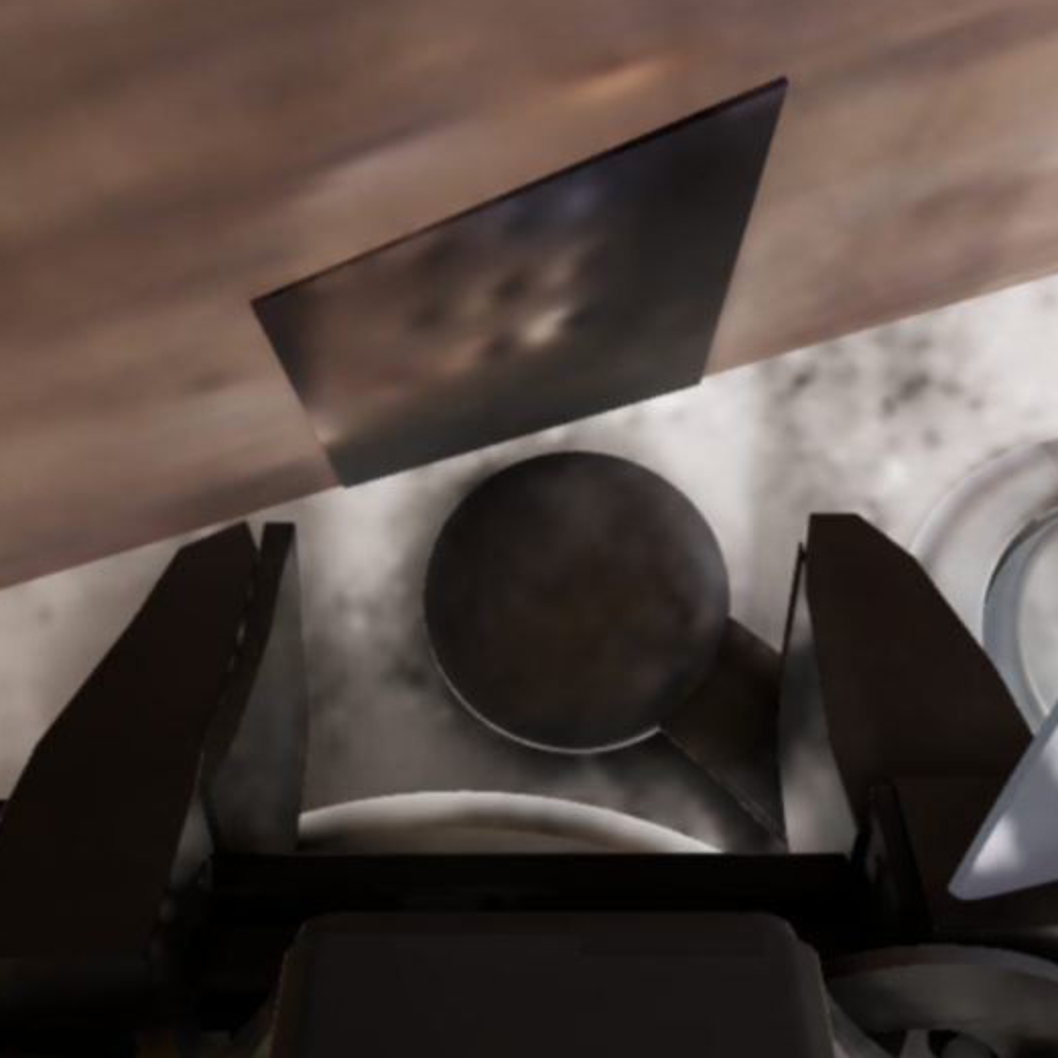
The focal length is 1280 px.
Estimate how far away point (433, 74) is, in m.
0.09
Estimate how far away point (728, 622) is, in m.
0.15
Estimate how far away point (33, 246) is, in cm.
9.2
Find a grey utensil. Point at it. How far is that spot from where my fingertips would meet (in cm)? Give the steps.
Where the fingertips would meet: at (543, 580), depth ≈ 13.9 cm
Grey utensil: at (638, 591), depth ≈ 14.5 cm
Forward = object depth - fingertip depth = 14.5 - 13.9 = 0.6 cm
Right of the fingertips ≈ 1.1 cm
Down from the fingertips ≈ 0.2 cm
Distance = √(forward² + right² + down²) = √(0.6² + 1.1² + 0.2²) = 1.3 cm
